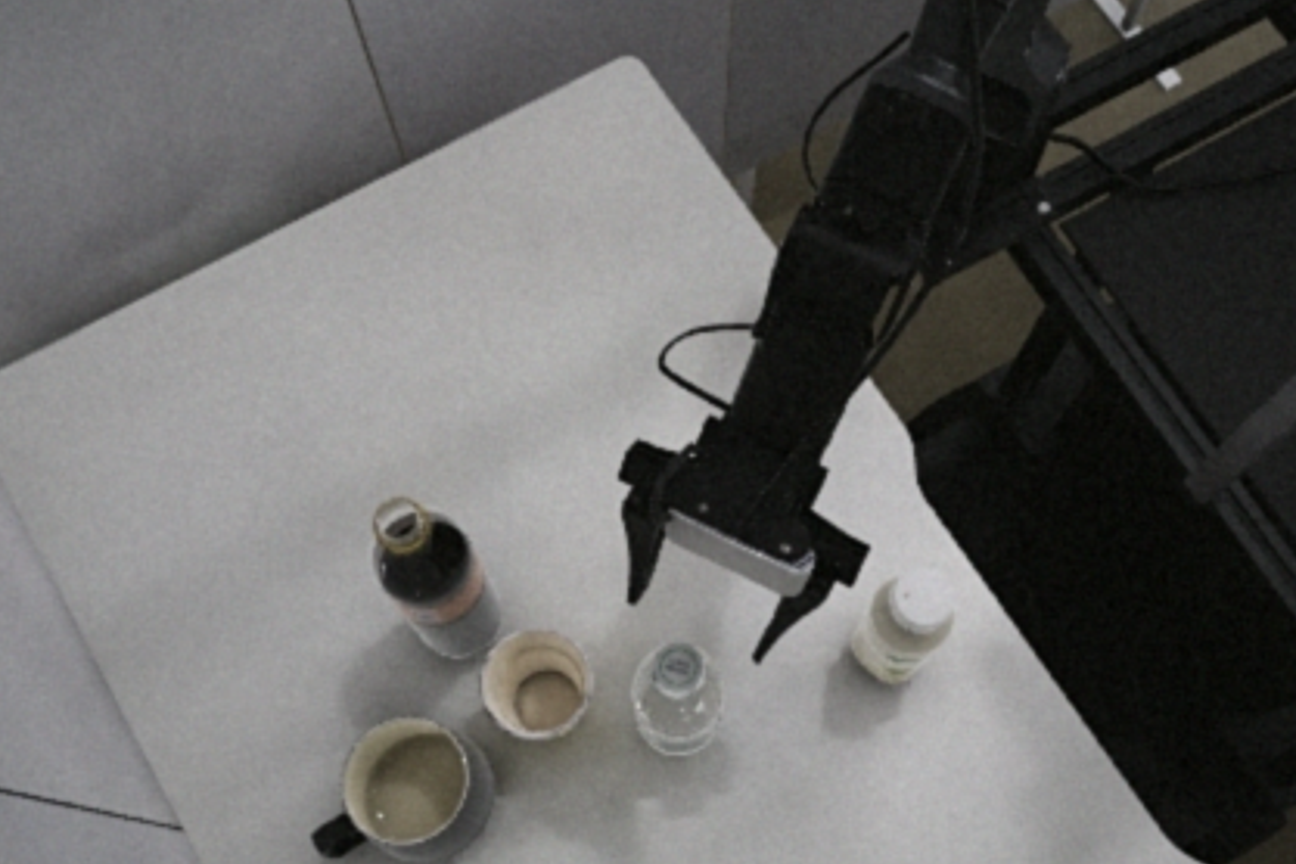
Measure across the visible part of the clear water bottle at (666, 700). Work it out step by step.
Real size ≈ 5.6 cm
Endpoints: (634, 700), (723, 700)
Size in pixels = 723 − 634 = 89 px
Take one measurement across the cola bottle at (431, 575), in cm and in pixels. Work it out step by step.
Real size ≈ 5.9 cm
Endpoints: (390, 599), (477, 550)
Size in pixels = √((477 − 390)² + (599 − 550)²) = 100 px
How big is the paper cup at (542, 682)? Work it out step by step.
Real size ≈ 7.5 cm
Endpoints: (479, 682), (592, 682)
Size in pixels = 592 − 479 = 113 px
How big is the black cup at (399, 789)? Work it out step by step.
Real size ≈ 9.9 cm
Endpoints: (342, 788), (493, 793)
Size in pixels = √((493 − 342)² + (793 − 788)²) = 151 px
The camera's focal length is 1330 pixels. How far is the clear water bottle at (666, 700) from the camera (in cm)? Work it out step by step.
Depth = focal length × real size / size in pixels = 1330 × 5.6 / 89 = 83.7 cm
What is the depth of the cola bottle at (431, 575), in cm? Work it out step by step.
Depth = focal length × real size / size in pixels = 1330 × 5.9 / 100 = 78.5 cm
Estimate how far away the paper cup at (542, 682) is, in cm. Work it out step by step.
Depth = focal length × real size / size in pixels = 1330 × 7.5 / 113 = 88.3 cm
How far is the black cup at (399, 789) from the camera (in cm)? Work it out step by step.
Depth = focal length × real size / size in pixels = 1330 × 9.9 / 151 = 87.2 cm
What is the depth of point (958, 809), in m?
0.949
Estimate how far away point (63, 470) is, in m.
0.997
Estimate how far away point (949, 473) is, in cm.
161.7
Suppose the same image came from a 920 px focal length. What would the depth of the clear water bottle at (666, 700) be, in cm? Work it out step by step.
Depth = focal length × real size / size in pixels = 920 × 5.6 / 89 = 57.9 cm
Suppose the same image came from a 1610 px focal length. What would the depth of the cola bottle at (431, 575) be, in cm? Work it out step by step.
Depth = focal length × real size / size in pixels = 1610 × 5.9 / 100 = 95.0 cm
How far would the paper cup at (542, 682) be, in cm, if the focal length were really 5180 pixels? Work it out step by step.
Depth = focal length × real size / size in pixels = 5180 × 7.5 / 113 = 343.8 cm
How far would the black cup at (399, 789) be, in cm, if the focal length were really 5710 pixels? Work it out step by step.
Depth = focal length × real size / size in pixels = 5710 × 9.9 / 151 = 374.4 cm
